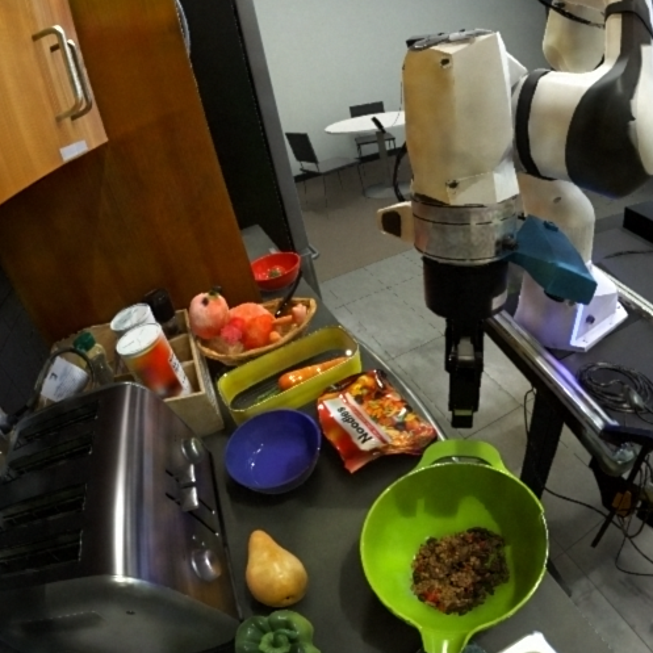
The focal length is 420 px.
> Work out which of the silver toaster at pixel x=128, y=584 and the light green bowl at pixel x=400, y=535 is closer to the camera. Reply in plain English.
From the camera's viewpoint, the closer of the silver toaster at pixel x=128, y=584 and the light green bowl at pixel x=400, y=535 is the silver toaster.
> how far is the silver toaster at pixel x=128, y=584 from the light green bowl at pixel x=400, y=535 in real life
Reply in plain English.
The light green bowl at pixel x=400, y=535 and the silver toaster at pixel x=128, y=584 are 296 millimeters apart.
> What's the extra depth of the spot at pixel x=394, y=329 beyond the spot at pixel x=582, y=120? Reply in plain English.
In this image, the spot at pixel x=394, y=329 is behind the spot at pixel x=582, y=120 by roughly 1984 millimeters.
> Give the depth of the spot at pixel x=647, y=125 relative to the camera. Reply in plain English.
The depth of the spot at pixel x=647, y=125 is 208 millimeters.
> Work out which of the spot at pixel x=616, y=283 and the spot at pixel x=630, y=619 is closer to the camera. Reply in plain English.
In the comparison between the spot at pixel x=616, y=283 and the spot at pixel x=630, y=619, the closer to the camera is the spot at pixel x=616, y=283.
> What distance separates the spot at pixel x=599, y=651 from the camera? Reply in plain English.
Measured from the camera, the spot at pixel x=599, y=651 is 273 millimeters away.
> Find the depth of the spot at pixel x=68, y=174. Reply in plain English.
From the look of it, the spot at pixel x=68, y=174 is 643 millimeters from the camera.
